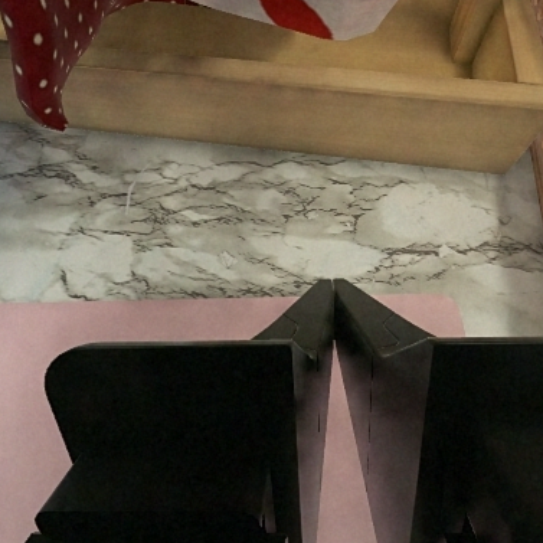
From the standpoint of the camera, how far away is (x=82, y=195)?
0.217 m

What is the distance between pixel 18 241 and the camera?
0.209 m

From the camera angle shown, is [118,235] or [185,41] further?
[185,41]

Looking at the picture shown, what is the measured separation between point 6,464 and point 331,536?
0.464ft

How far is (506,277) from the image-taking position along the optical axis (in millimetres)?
163

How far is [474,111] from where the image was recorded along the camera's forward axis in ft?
0.491

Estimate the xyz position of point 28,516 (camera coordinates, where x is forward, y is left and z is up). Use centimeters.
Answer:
(15.2, 9.7, -9.8)

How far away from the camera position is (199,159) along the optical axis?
0.715 feet

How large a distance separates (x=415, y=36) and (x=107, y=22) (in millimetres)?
258

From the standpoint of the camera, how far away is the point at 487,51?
0.187 meters

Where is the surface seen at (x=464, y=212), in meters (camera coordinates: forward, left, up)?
(0.180, -0.117, 0.036)

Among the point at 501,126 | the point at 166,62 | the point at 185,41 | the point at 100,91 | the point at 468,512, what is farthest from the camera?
the point at 185,41

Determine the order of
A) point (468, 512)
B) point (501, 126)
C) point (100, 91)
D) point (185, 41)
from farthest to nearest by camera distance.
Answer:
point (185, 41) > point (100, 91) > point (501, 126) > point (468, 512)

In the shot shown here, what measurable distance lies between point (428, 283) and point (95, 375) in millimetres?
165

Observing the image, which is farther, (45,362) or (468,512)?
(45,362)

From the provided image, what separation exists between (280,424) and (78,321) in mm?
173

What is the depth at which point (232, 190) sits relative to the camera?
0.205m

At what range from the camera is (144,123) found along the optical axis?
21.7 centimetres

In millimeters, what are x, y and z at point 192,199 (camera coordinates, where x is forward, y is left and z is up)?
(206, 48, 47)

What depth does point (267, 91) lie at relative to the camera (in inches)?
6.69

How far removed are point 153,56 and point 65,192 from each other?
102mm

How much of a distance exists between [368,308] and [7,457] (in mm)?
176
